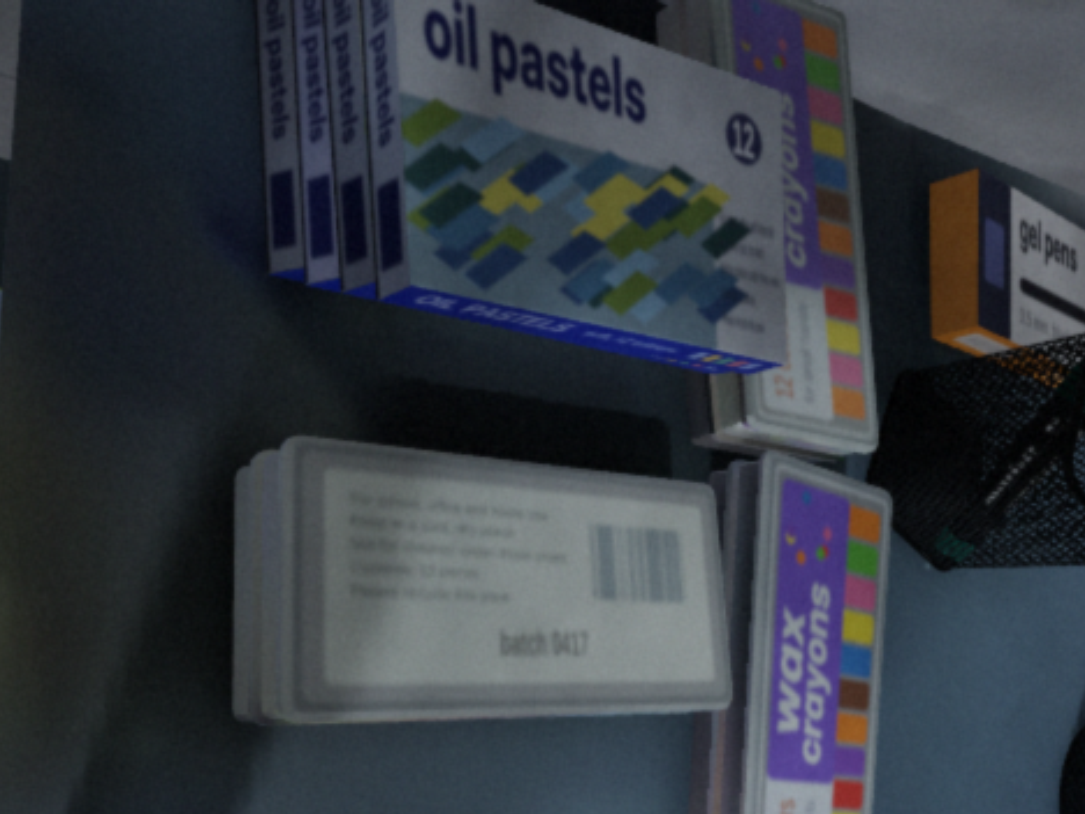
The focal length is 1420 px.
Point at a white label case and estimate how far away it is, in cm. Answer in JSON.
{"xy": [478, 571], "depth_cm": 41.5}
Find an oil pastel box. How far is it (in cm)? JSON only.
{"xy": [615, 172], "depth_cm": 42.0}
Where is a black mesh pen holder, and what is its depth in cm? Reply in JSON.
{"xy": [919, 409], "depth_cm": 60.8}
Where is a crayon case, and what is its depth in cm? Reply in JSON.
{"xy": [775, 708], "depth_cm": 50.2}
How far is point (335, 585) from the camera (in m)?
0.382
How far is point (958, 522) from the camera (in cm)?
59.3
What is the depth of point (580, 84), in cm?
41.4
